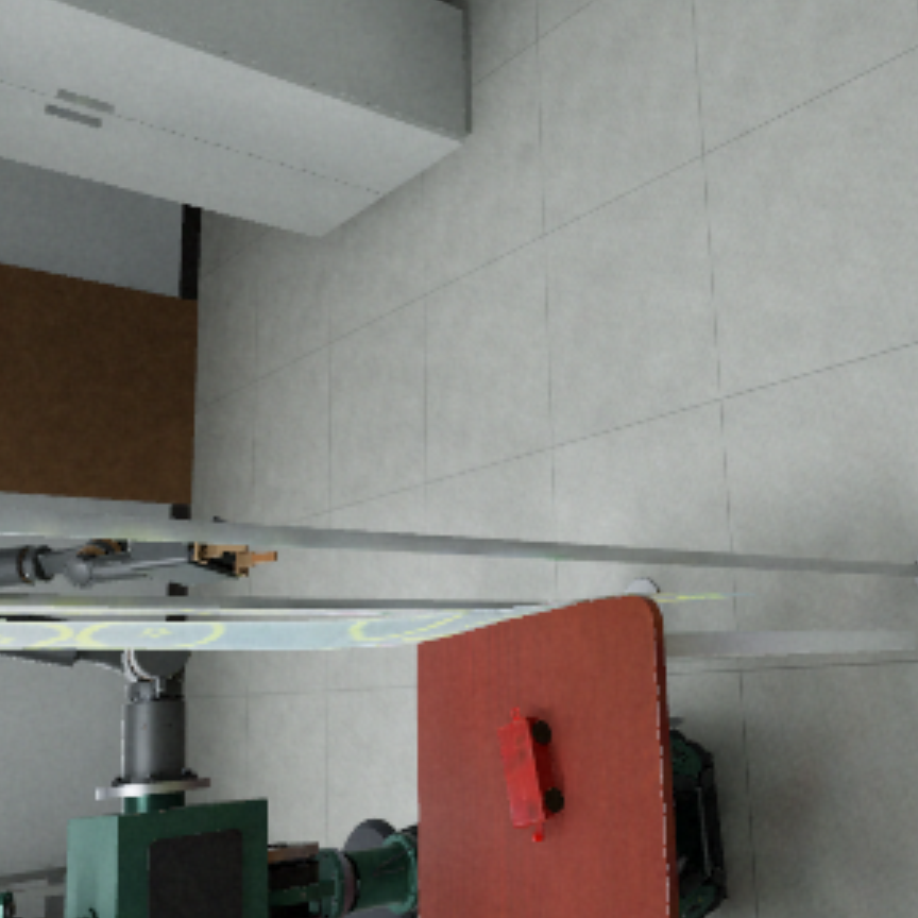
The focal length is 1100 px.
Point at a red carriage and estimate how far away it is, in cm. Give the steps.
Position in the image: (533, 760)
Opposite edges: (522, 717), (543, 840)
Size in pixels = √((543 − 522)² + (840 − 717)²) = 125 px
Real size ≈ 17.7 cm
Distance from the camera = focal length × real size ÷ size in pixels = 1100 × 17.7 ÷ 125 = 155.8 cm
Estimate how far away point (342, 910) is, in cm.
184.4
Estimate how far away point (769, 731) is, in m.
2.28
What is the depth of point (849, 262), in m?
2.26
